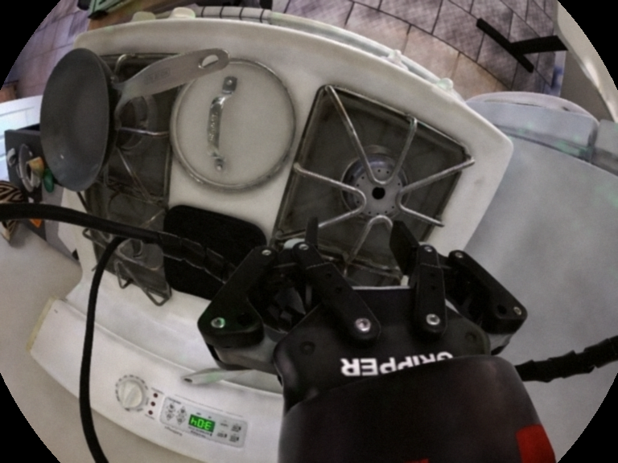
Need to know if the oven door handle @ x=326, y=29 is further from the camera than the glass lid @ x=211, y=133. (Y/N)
Y
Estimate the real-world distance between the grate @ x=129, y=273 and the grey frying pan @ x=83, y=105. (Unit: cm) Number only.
30.5
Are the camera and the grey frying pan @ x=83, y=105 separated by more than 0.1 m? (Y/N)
Y
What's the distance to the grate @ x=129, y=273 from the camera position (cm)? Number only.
34.1
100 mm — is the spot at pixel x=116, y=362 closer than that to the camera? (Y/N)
N
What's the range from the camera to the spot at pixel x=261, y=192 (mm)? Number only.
301
